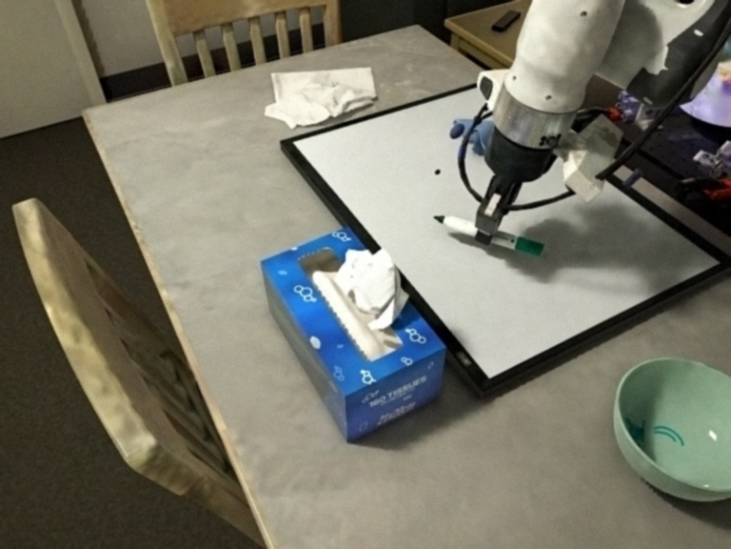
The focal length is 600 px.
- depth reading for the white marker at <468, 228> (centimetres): 82.0
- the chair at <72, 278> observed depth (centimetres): 69.2
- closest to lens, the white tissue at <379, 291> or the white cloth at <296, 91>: white tissue
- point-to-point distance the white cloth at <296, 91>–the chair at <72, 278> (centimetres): 64.2
